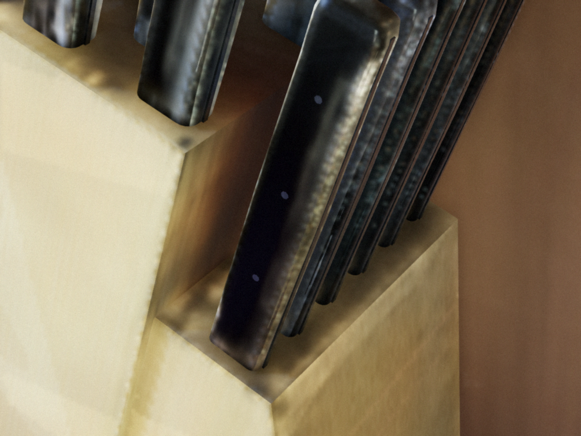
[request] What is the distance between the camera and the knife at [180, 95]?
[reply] Roughly 262 millimeters.
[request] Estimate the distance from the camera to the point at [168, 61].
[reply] The point at [168, 61] sits about 259 millimeters away.
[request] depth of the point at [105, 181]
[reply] I'd say 282 millimeters.
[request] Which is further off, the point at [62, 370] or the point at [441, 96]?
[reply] The point at [62, 370] is more distant.
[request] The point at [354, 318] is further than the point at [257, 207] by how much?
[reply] Something like 54 millimeters.
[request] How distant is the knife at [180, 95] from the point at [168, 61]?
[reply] approx 8 millimeters
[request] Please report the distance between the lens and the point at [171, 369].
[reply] I'd estimate 311 millimeters.
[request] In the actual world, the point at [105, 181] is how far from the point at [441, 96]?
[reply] Around 84 millimeters.
